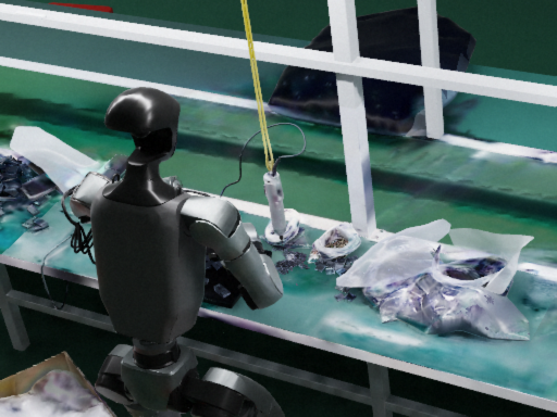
Prompt: which is deeper the surface at (330, 368) or the upright post at (361, 200)
Response: the surface at (330, 368)

Prompt: What's the camera's distance to the surface at (312, 111)?
Response: approximately 10.5 ft

Prompt: Does the surface at (219, 401) appear deeper in the image than the surface at (374, 128)?
Response: no

Prompt: What distance separates the surface at (493, 380) from the camera?
Response: approximately 7.8 ft

Prompt: Please report the distance between the lens and the surface at (471, 283).
Response: approximately 8.2 ft

Prompt: Would you say the surface at (351, 363) sits under 20 ft away from the camera?
Response: yes

